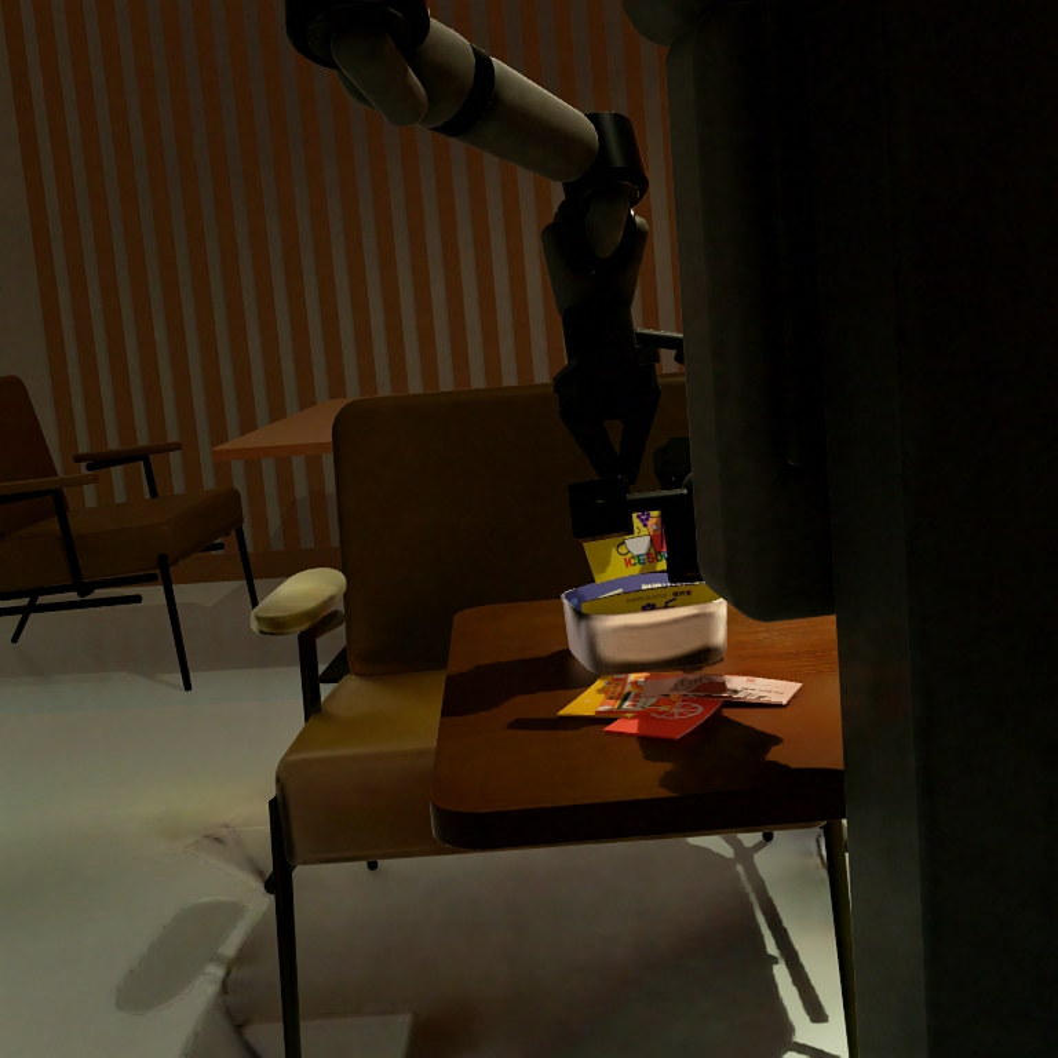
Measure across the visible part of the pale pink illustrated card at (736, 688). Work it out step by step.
Real size ≈ 11.5 cm
Edges: (643, 684), (797, 691)
Size in pixels = √((797 − 643)² + (691 − 684)²) = 154 px
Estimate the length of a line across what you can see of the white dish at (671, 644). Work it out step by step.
Real size ≈ 13.2 cm
Edges: (567, 632), (727, 639)
Size in pixels = √((727 − 567)² + (639 − 632)²) = 160 px
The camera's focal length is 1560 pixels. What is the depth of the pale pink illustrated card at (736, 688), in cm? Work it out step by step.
Distance from the camera = focal length × real size / size in pixels = 1560 × 11.5 / 154 = 116.5 cm
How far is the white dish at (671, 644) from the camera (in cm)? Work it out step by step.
Distance from the camera = focal length × real size / size in pixels = 1560 × 13.2 / 160 = 128.7 cm
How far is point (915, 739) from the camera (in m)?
0.614
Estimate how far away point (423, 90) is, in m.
1.019
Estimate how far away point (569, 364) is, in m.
1.225
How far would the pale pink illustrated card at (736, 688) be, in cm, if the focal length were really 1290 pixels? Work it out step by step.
Distance from the camera = focal length × real size / size in pixels = 1290 × 11.5 / 154 = 96.3 cm
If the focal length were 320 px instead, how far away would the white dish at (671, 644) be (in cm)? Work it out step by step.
Distance from the camera = focal length × real size / size in pixels = 320 × 13.2 / 160 = 26.4 cm
